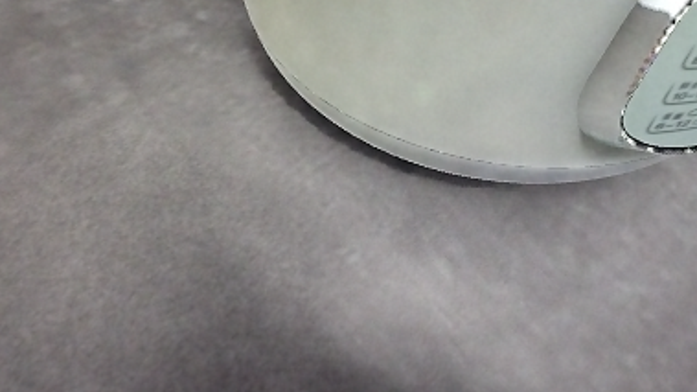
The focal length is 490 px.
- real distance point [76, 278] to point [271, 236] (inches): 3.0
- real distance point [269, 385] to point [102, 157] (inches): 5.1
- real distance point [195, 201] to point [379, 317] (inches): 3.6
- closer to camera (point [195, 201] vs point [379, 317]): point [379, 317]
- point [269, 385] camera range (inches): 6.6
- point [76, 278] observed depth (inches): 7.5
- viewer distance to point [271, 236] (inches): 7.9
